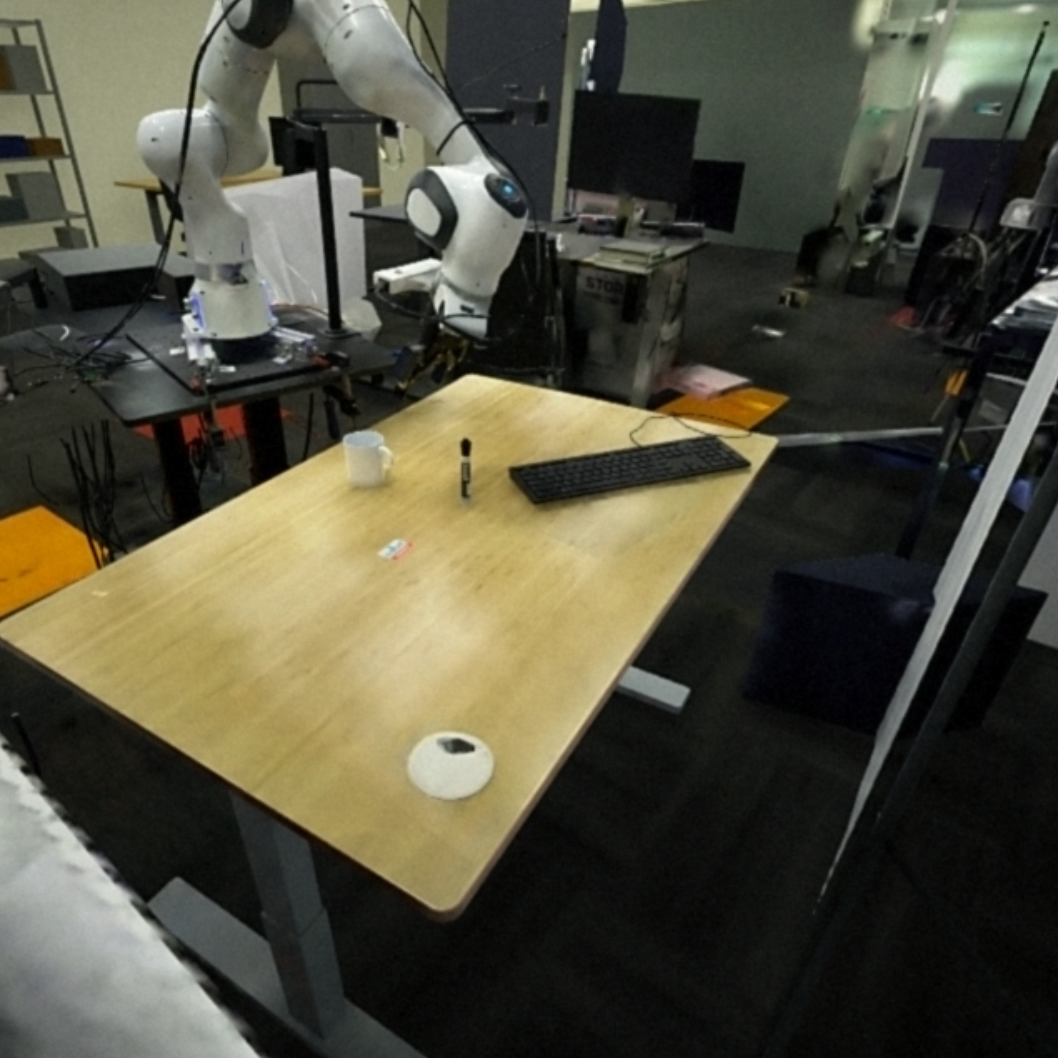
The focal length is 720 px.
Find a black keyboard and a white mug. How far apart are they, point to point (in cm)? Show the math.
Black keyboard: pixel (660, 469), depth ≈ 132.1 cm
White mug: pixel (362, 455), depth ≈ 127.1 cm
Offset in the image plane ≈ 54.1 cm
Depth offset = 132.1 - 127.1 = 5.0 cm
Distance = √(offset in the image plane² + depth offset²) = √(54.1² + 5.0²) = 54.3 cm
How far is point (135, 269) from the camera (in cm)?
190.0
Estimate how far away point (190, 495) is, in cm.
236.1
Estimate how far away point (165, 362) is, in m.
1.49
